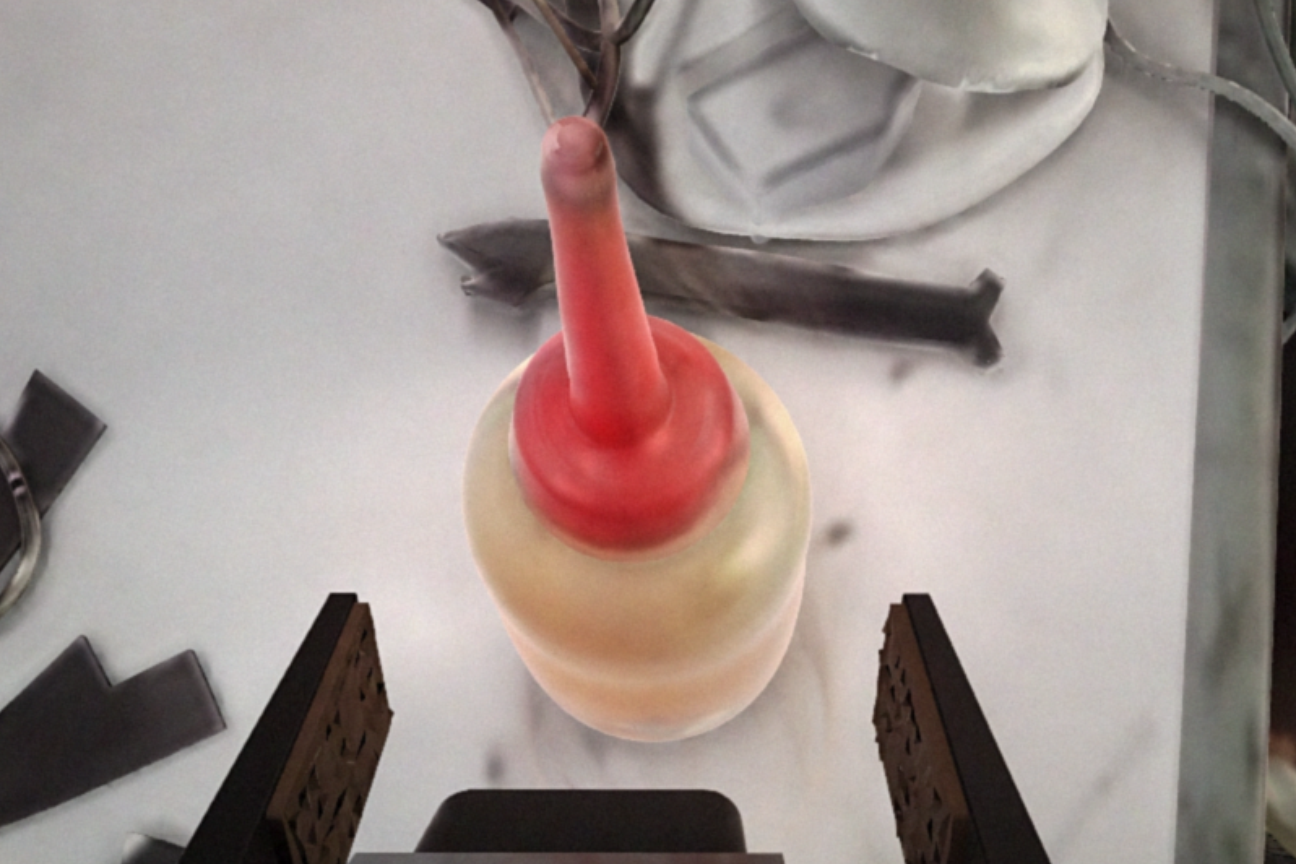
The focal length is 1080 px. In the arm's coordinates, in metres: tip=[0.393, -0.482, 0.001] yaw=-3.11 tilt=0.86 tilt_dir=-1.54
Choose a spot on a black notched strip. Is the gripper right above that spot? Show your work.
Black notched strip: pixel (785, 288)
Going straight down, the gripper lands at: (631, 666)
Offset right in the image ≈ 0.036 m
Offset up in the image ≈ 0.111 m
Image right, in the arm's axes = (cos(yaw), sin(yaw)) = (cos(-3.11), sin(-3.11)) = (-1.000, -0.032)
Image up, in the arm's axes = (-sin(yaw), cos(yaw)) = (0.032, -1.000)
Move = offset right × image right + offset up × image up = 0.036 × (-1.000, -0.032) + 0.111 × (0.032, -1.000) = (-0.032, -0.112) m
Target = tip + move = (0.393, -0.482) + (-0.032, -0.112) = (0.361, -0.594) m
Length of the move = √((-0.032)² + (-0.112)²) = 0.116 m
Lined up (within 0.02 m)? 0.116 ≥ 0.02, so no
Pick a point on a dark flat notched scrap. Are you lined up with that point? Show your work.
Dark flat notched scrap: pixel (26, 749)
Going straight down, the gripper lands at: (631, 666)
Offset right in the image ≈ -0.141 m
Offset up in the image ≈ -0.004 m
Image right, in the arm's axes = (cos(yaw), sin(yaw)) = (cos(-3.11), sin(-3.11)) = (-1.000, -0.032)
Image up, in the arm's axes = (-sin(yaw), cos(yaw)) = (0.032, -1.000)
Move = offset right × image right + offset up × image up = -0.141 × (-1.000, -0.032) + (-0.004) × (0.032, -1.000) = (0.141, 0.009) m
Target = tip + move = (0.393, -0.482) + (0.141, 0.009) = (0.534, -0.473) m
Length of the move = √(0.141² + 0.009²) = 0.141 m
Lined up (within 0.02 m)? 0.141 ≥ 0.02, so no
